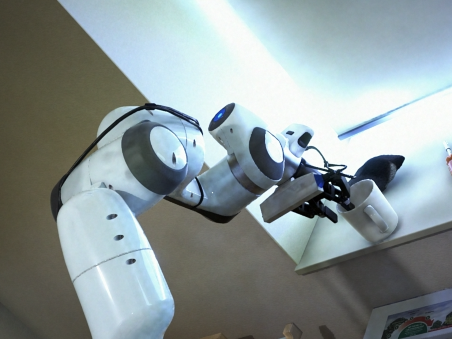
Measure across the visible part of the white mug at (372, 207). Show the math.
Physical size ≈ 8.6 cm
Opposite edges: (353, 227), (384, 196)
Size in pixels = √((384 − 353)² + (227 − 196)²) = 44 px
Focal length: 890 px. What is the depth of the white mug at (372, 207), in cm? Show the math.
Distance = focal length × physical size ÷ size in pixels = 890 × 8.6 ÷ 44 = 174.0 cm
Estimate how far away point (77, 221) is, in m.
1.115
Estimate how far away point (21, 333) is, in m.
2.491
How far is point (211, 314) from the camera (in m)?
2.153
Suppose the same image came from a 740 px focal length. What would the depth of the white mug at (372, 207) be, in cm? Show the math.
Distance = focal length × physical size ÷ size in pixels = 740 × 8.6 ÷ 44 = 144.6 cm
